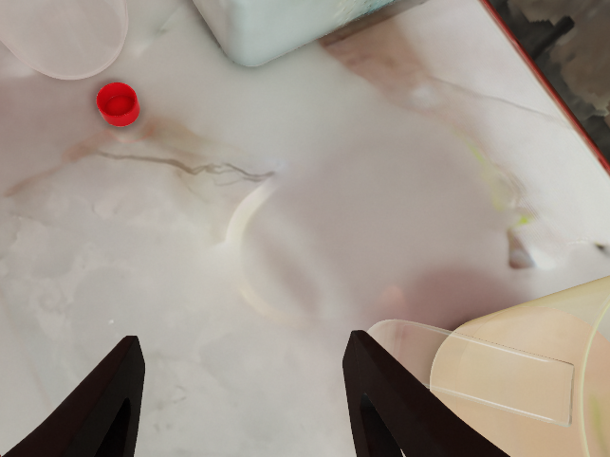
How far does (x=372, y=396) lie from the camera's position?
0.249 ft

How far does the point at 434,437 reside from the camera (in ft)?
0.182

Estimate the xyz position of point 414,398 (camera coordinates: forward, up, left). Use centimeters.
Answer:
(6.5, -3.1, -1.8)

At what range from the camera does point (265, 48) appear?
0.299m

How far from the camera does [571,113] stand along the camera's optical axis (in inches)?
14.49

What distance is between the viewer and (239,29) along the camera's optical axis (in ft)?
0.884

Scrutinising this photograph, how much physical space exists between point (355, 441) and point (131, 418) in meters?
0.055

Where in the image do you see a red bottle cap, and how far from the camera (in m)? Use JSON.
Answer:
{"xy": [121, 100], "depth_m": 0.276}

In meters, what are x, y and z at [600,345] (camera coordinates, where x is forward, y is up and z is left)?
(0.257, -0.078, -0.177)

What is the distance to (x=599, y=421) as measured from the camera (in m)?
0.240

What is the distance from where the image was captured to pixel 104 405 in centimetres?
5.9

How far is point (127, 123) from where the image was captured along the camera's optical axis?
10.58 inches
